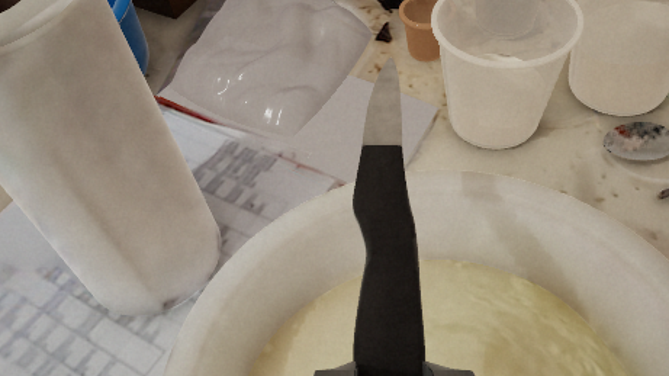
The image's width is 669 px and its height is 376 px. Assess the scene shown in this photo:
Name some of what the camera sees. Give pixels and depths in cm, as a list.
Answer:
- black handled knife (383, 195): 26.8 cm
- metal spoon (649, 140): 52.8 cm
- translucent tub (512, 45): 55.1 cm
- white plastic bag (257, 70): 57.2 cm

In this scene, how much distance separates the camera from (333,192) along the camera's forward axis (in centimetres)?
36.4

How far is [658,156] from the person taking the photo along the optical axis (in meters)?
0.51

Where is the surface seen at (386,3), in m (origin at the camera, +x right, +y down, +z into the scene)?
(0.055, -0.193, 0.684)

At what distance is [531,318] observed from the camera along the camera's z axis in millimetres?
343

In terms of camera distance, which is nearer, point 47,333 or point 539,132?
point 47,333

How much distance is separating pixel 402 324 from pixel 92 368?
28.4cm

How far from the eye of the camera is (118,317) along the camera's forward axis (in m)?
0.46

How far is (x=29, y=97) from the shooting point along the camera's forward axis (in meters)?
0.30

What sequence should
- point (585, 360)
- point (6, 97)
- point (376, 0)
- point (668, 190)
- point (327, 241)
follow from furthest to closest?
point (376, 0)
point (668, 190)
point (327, 241)
point (585, 360)
point (6, 97)

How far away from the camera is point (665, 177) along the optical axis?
50.7 cm

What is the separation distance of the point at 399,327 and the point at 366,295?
0.057 feet

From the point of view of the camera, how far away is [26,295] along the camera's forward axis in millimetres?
474

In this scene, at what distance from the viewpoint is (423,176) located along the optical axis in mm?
364

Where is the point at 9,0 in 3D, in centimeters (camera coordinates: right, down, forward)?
(-17.0, -9.8, 34.2)

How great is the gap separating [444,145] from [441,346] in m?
0.26

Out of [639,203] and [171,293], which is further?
[639,203]

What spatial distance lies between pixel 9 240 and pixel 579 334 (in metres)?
0.42
